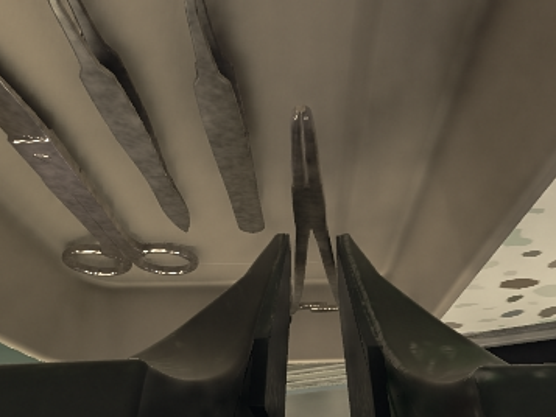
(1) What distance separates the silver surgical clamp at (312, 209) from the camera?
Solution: 11.1 cm
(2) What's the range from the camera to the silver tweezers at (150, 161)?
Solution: 14.9 cm
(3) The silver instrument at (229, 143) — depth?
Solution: 13.9 cm
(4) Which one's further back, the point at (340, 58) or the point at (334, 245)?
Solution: the point at (334, 245)
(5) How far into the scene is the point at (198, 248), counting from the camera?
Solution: 21.2 cm
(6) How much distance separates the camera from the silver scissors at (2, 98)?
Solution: 12.9 cm
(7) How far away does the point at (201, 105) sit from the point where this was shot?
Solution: 12.4 cm
